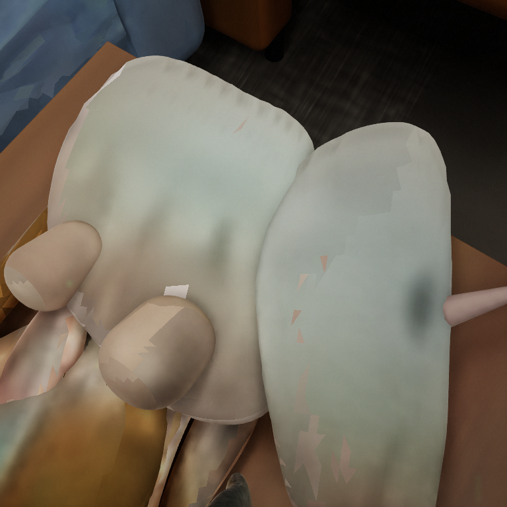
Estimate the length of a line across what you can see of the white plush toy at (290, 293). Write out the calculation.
Physical span ~ 18.7 cm
Edges: (47, 208), (449, 349)
Apparent span = sqrt((449 - 47)**2 + (349 - 208)**2) = 426 px
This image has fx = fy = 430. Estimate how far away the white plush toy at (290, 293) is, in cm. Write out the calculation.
Depth = focal length * physical span / apparent span = 430 * 18.7 / 426 = 18.9 cm
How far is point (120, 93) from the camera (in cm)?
22.9
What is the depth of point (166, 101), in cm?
22.7
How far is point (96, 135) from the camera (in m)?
0.216
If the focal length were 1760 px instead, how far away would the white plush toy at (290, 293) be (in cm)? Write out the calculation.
Depth = focal length * physical span / apparent span = 1760 * 18.7 / 426 = 77.3 cm
